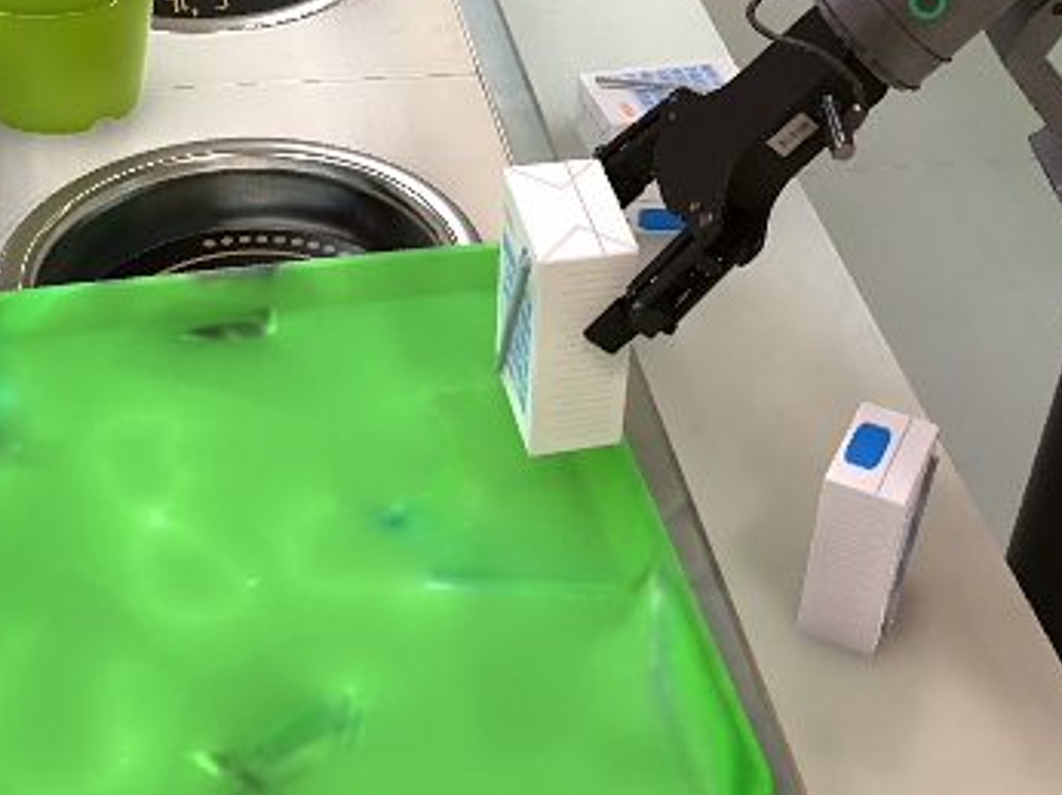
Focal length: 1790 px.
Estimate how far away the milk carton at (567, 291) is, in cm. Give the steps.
True size ≈ 12.0 cm
Endpoints: (562, 450), (573, 160)
Apparent size = sqrt((573 - 562)^2 + (450 - 160)^2) = 290 px
Distance from the camera = focal length * true size / apparent size = 1790 * 12.0 / 290 = 74.1 cm
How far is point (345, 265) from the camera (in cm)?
86.9
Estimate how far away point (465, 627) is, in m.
0.716
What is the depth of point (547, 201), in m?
0.701
